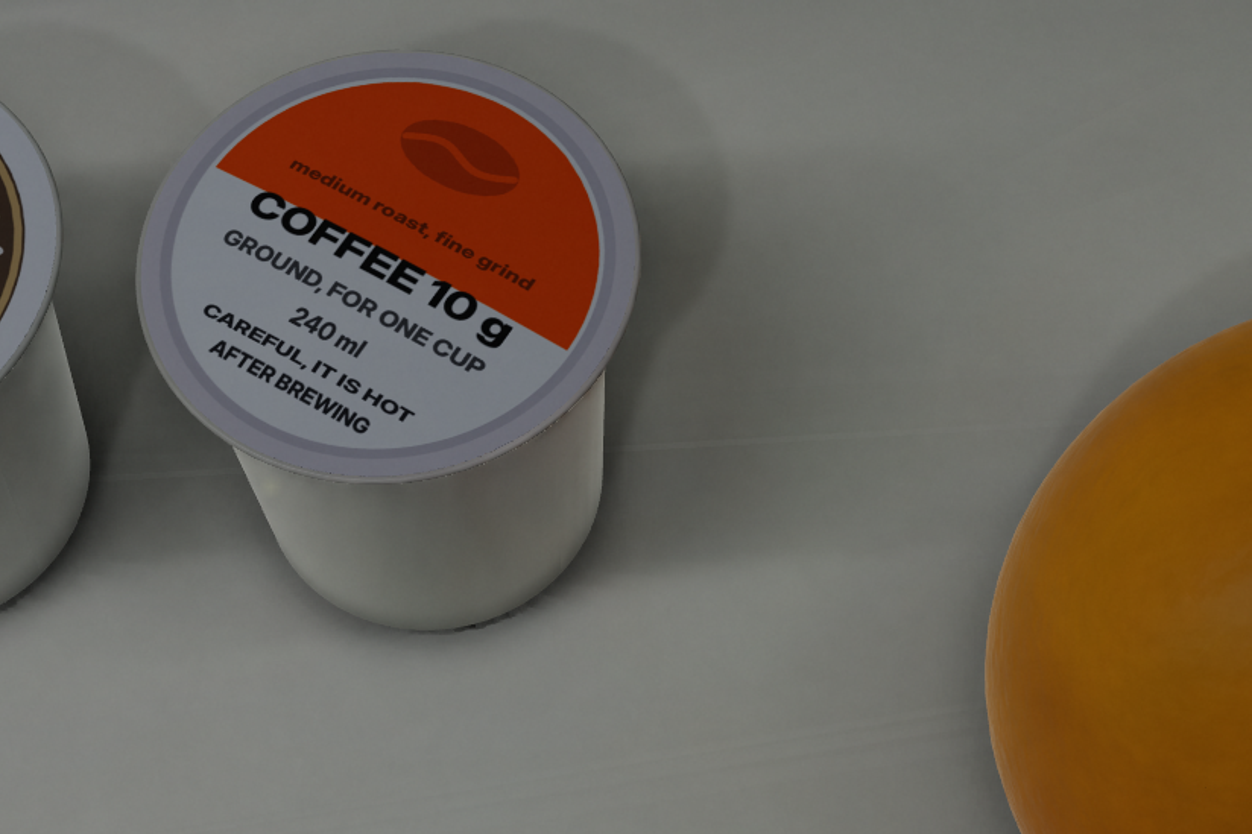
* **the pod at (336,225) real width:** 1.8 inches
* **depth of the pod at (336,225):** 12.0 inches
